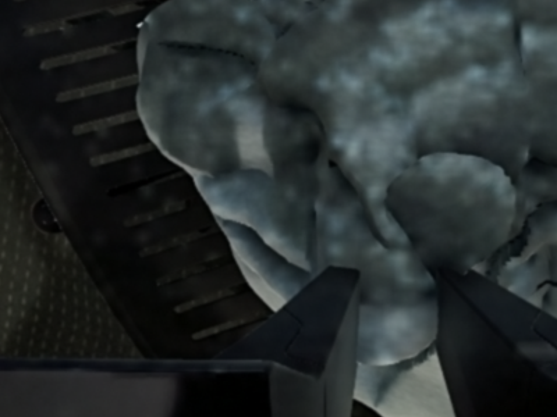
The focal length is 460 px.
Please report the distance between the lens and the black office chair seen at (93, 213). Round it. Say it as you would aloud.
thirty-six centimetres
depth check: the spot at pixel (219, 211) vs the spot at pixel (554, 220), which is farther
the spot at pixel (219, 211)
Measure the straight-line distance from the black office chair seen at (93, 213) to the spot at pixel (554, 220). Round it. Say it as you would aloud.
thirty-three centimetres
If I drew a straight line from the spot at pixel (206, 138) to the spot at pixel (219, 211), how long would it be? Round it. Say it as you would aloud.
two centimetres
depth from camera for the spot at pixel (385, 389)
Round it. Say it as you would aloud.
sixteen centimetres
